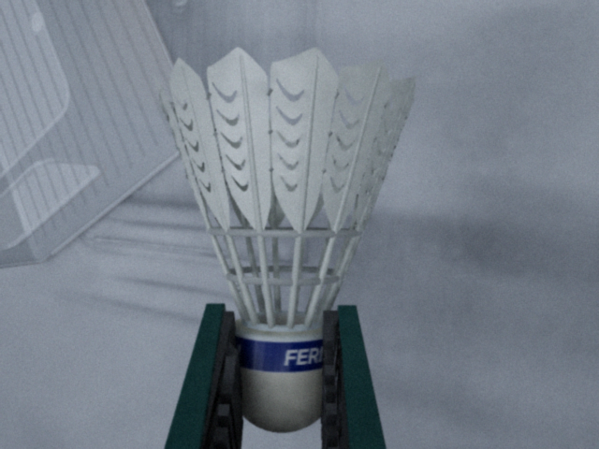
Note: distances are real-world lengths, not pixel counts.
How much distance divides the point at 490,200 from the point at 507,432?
83 mm

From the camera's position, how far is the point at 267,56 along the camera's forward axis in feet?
0.726

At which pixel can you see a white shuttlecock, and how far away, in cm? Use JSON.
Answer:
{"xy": [265, 362], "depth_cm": 10.5}

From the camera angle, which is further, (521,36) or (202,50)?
(202,50)

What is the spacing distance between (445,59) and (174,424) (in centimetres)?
15.6

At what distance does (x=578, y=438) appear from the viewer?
16.6 centimetres

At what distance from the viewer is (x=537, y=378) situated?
17.2cm

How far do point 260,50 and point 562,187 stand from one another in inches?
5.36

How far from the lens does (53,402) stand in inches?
12.01

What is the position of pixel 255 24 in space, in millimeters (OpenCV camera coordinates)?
(-20, -90, 224)

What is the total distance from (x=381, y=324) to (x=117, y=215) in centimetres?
15.8

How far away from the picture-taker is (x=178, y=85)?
98 mm

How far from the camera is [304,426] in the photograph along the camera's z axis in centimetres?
11.0

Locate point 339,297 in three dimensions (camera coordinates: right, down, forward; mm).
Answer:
(17, 31, 208)

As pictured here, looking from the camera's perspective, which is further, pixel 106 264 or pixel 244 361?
pixel 106 264

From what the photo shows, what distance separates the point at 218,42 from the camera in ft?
0.769

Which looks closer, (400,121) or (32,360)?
(400,121)

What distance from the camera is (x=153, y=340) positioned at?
0.261 m
